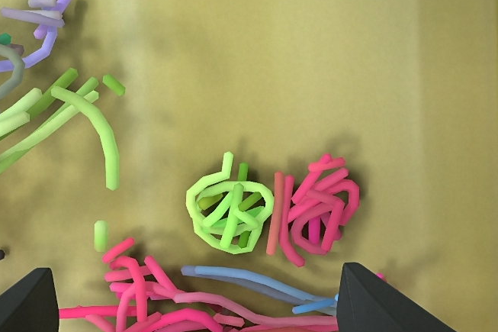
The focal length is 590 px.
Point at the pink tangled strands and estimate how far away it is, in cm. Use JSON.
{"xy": [319, 206], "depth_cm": 27.7}
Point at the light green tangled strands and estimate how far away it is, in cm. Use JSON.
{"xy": [238, 187], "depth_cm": 27.2}
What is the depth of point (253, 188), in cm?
27.5
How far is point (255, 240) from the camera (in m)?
0.281
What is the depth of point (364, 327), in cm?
10.1
